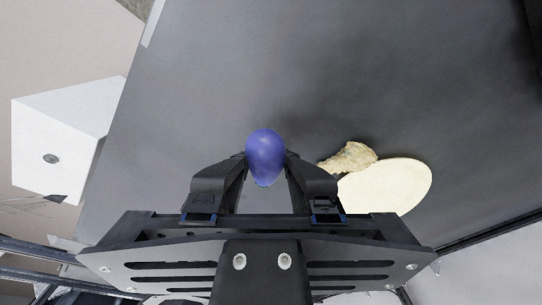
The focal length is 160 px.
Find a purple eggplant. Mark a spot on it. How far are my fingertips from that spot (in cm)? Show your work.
Where the fingertips would meet: at (265, 152), depth ≈ 16.8 cm
Purple eggplant: at (262, 162), depth ≈ 13.8 cm
Ahead = object depth - fingertip depth = 13.8 - 16.8 = -3.0 cm
Right of the fingertips ≈ -0.2 cm
Down from the fingertips ≈ 0.8 cm
Straight-line distance = sqrt(ahead^2 + right^2 + down^2) = sqrt((-3.0)^2 + (-0.2)^2 + 0.8^2) = 3.1 cm
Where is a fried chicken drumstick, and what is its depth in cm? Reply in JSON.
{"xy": [354, 159], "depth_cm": 21.6}
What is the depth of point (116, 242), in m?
0.073
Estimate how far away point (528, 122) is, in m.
0.231
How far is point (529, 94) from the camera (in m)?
0.208
